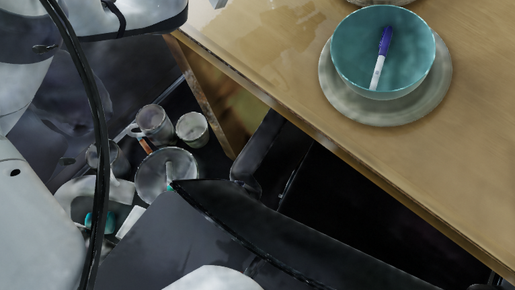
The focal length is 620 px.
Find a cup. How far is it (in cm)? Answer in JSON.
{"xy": [190, 122], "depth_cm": 190.2}
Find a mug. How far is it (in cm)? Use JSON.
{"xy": [150, 118], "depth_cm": 185.9}
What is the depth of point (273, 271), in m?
0.846
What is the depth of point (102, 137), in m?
0.481
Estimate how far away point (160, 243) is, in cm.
87.5
